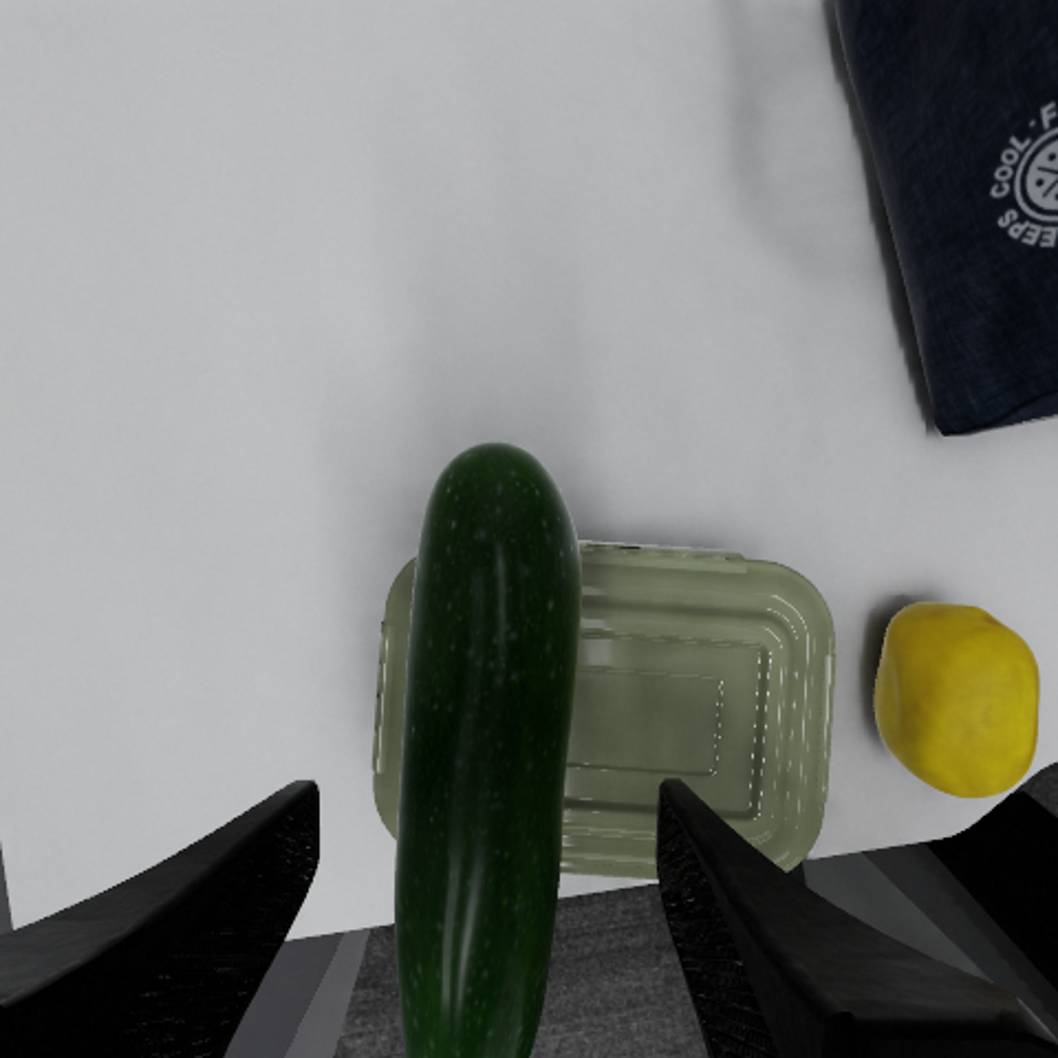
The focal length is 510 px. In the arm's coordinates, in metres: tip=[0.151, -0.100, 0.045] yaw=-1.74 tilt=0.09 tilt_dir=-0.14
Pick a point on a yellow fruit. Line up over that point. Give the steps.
Yellow fruit: at (931, 717)
Where the gripper would land: (501, 749)
Gap right in the image ≈ 0.148 m
Gap up in the image ≈ 0.003 m
Image right, in the arm's axes = (cos(yaw), sin(yaw)) = (cos(-1.74), sin(-1.74)) = (-0.168, -0.986)
Image up, in the arm's axes = (-sin(yaw), cos(yaw)) = (0.986, -0.168)
Move = gap right × image right + gap up × image up = 0.148 × (-0.168, -0.986) + 0.003 × (0.986, -0.168) = (-0.022, -0.146) m
New position = tip + move = (0.151, -0.100) + (-0.022, -0.146) = (0.129, -0.246) m
Distance to move = √((-0.022)² + (-0.146)²) = 0.148 m
Already lined up (within 0.02 m)? 0.148 ≥ 0.02, so no
